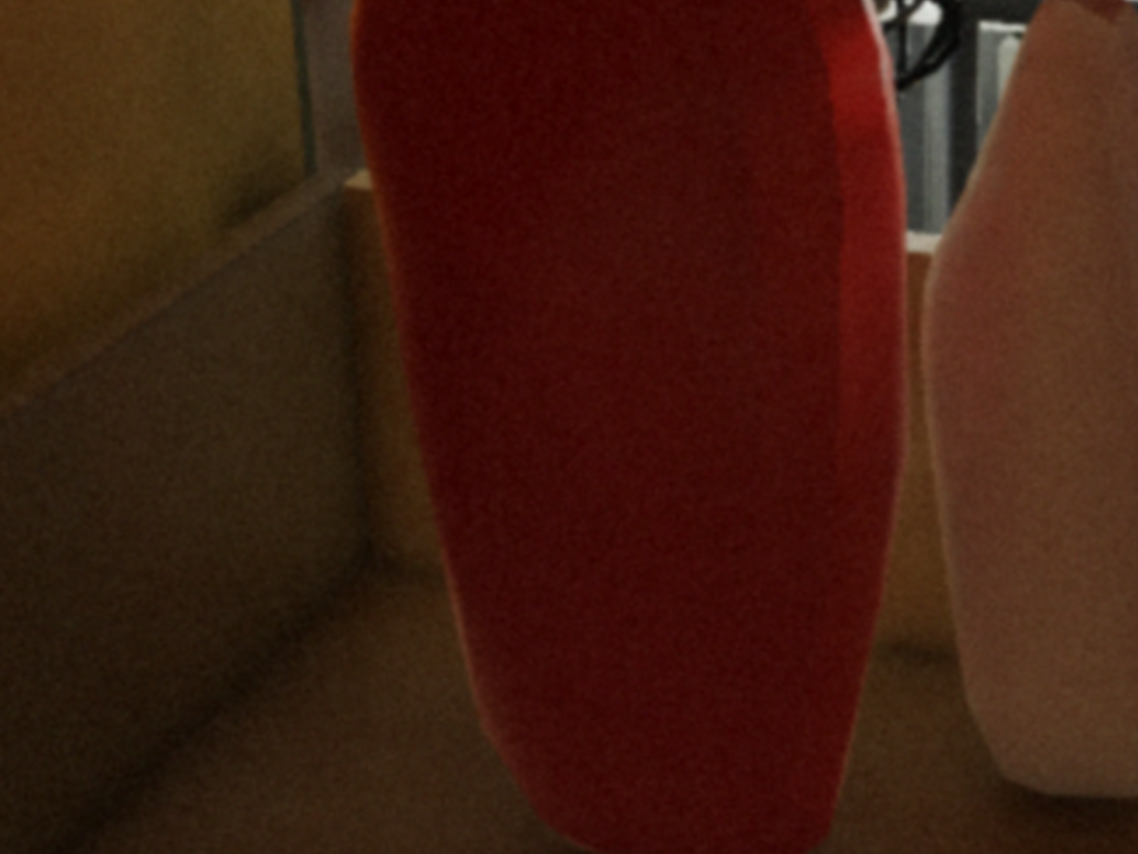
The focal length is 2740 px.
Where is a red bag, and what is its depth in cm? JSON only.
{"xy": [614, 71], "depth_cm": 41.2}
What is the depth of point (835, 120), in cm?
41.8
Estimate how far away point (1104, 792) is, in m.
0.510
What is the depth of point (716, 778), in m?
0.464
